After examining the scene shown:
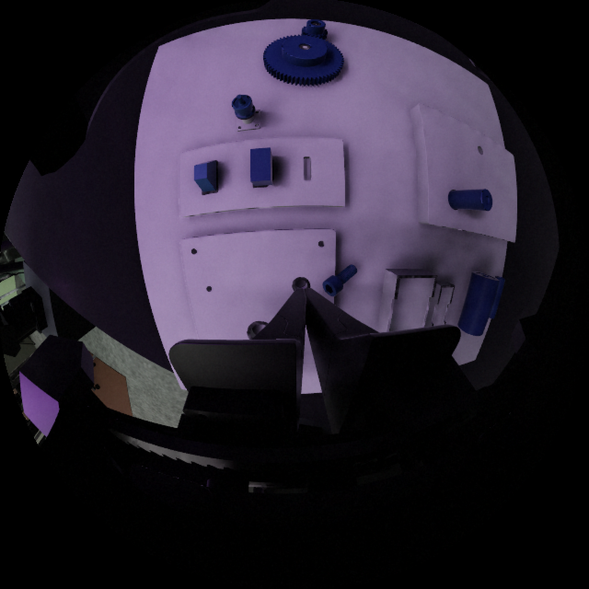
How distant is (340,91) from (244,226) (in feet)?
0.440

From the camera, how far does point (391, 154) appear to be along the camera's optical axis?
118 millimetres

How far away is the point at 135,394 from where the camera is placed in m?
1.242

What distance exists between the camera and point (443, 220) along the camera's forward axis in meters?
0.124

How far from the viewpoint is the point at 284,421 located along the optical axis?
42mm

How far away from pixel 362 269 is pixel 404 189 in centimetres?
7.4

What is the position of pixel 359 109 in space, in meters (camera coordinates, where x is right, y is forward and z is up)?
(0.049, 0.105, 0.140)

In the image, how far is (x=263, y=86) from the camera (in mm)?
96

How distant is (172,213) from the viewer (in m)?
0.129

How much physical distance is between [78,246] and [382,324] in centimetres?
32.6

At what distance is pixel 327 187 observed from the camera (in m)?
0.121

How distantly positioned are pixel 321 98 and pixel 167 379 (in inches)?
62.52

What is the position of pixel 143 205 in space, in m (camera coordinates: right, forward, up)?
(-0.123, 0.124, 0.072)

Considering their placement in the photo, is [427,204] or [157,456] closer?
[157,456]

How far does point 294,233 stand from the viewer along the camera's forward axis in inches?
5.16

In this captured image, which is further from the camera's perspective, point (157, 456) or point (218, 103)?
point (218, 103)

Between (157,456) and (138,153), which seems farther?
(138,153)
